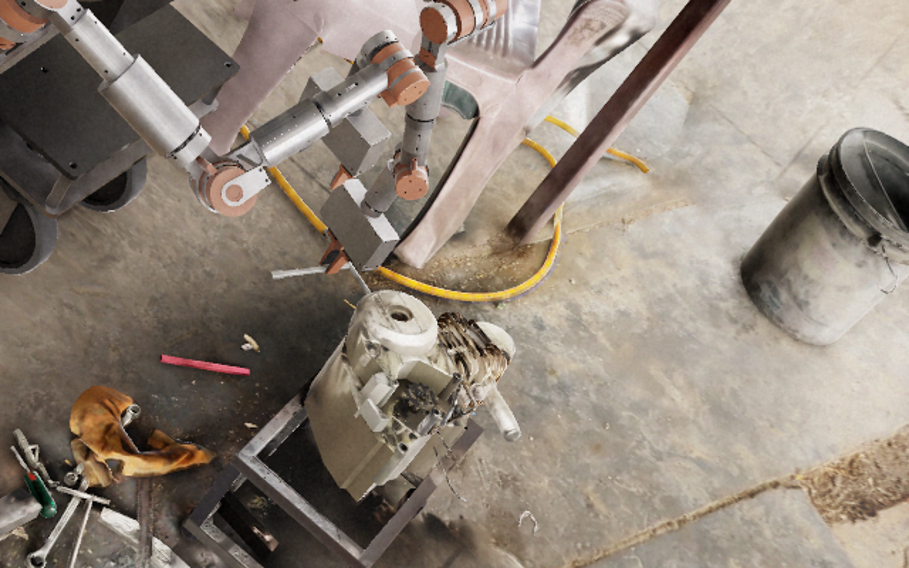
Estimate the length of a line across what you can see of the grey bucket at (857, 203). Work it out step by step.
Real size ≈ 29.0 cm
Edges: (792, 197), (901, 282)
Size in pixels = √((901 - 792)² + (282 - 197)²) = 138 px
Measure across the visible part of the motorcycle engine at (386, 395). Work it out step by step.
Real size ≈ 31.7 cm
Edges: (307, 397), (499, 394)
Size in pixels = √((499 - 307)² + (397 - 394)²) = 192 px
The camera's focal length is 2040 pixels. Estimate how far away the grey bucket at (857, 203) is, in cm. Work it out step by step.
Depth = focal length × real size / size in pixels = 2040 × 29.0 / 138 = 428.7 cm
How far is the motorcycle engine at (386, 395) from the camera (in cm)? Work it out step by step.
Depth = focal length × real size / size in pixels = 2040 × 31.7 / 192 = 336.8 cm
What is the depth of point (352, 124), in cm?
301.6
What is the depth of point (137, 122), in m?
2.730
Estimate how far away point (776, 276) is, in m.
4.349
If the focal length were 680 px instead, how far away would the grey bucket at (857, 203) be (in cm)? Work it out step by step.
Depth = focal length × real size / size in pixels = 680 × 29.0 / 138 = 142.9 cm
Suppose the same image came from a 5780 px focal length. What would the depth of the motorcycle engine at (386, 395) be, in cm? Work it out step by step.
Depth = focal length × real size / size in pixels = 5780 × 31.7 / 192 = 954.3 cm
